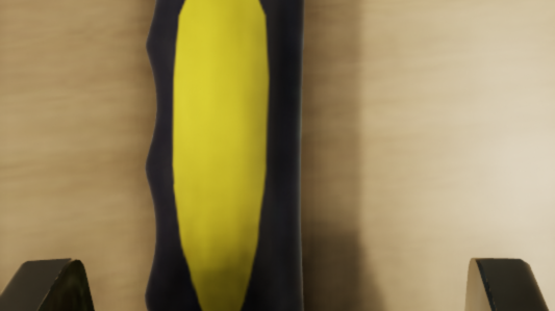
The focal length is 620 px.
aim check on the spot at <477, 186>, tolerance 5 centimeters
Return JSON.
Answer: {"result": true}
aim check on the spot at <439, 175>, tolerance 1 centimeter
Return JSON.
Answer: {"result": false}
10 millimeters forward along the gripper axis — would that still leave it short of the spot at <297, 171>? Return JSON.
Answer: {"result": true}
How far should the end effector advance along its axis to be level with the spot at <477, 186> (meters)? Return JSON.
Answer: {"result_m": 0.034}
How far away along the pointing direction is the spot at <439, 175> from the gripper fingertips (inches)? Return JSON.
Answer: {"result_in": 1.4}
